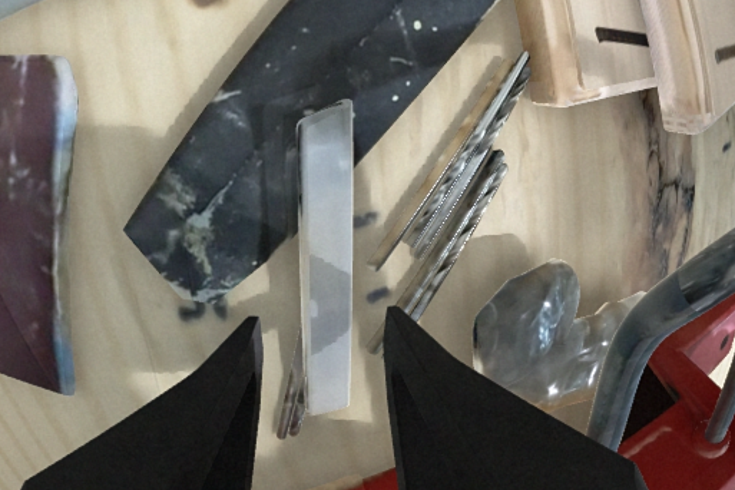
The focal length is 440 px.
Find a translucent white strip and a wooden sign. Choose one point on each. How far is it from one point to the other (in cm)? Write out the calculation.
Translucent white strip: pixel (325, 229), depth ≈ 10.6 cm
Wooden sign: pixel (595, 17), depth ≈ 10.3 cm
Difference across the image ≈ 9.9 cm
Depth difference = 10.6 - 10.3 = 0.3 cm
Total distance = √(difference across the image² + depth difference²) = √(9.9² + 0.3²) = 9.9 cm
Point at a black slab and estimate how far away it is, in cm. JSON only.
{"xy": [350, 10], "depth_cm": 9.9}
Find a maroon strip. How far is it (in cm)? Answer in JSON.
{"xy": [6, 262], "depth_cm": 10.2}
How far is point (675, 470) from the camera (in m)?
0.10
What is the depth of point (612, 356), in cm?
7.0
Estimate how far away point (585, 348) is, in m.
0.12
